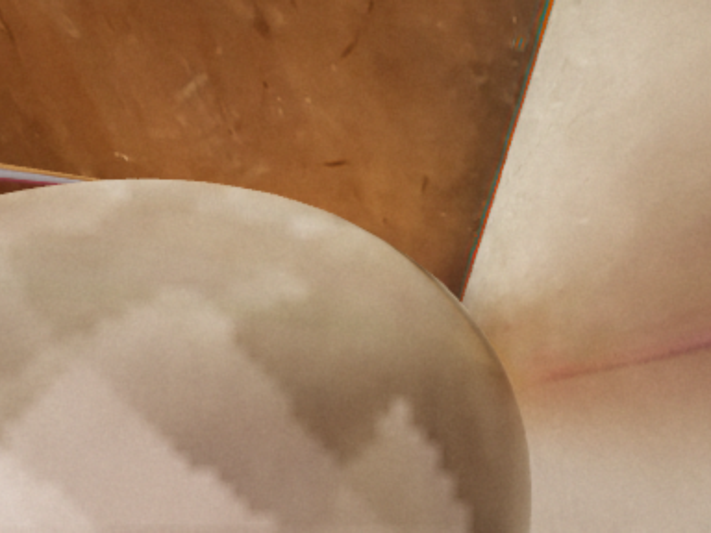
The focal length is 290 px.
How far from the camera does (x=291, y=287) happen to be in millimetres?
68

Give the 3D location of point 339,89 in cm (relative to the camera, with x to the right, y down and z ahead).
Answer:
(-0.6, -9.8, 16.4)

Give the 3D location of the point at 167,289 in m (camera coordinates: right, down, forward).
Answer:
(-0.035, 0.004, 0.063)

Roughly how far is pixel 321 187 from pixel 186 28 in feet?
0.32

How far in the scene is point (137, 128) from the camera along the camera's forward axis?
0.19m

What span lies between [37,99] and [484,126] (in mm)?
244

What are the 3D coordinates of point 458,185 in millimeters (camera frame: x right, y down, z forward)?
(72, -54, 187)

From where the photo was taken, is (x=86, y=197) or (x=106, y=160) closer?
(x=86, y=197)

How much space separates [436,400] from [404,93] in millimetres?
160

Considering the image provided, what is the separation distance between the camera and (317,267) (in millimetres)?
74

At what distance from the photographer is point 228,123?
0.18m

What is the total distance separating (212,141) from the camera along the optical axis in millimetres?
188

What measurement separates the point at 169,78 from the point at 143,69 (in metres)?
0.01

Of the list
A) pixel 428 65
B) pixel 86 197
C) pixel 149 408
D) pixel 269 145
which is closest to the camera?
pixel 149 408

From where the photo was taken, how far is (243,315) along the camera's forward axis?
62mm

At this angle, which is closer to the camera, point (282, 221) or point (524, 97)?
point (282, 221)

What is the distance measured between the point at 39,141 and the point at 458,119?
9.48 inches

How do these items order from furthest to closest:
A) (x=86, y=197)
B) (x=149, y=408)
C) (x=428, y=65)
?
(x=428, y=65) → (x=86, y=197) → (x=149, y=408)

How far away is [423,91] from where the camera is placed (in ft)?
0.52

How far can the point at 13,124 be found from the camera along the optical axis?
19.4cm

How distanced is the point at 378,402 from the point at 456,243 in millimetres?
176

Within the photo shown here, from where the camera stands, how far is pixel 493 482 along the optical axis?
69 mm

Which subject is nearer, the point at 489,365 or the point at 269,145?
the point at 489,365
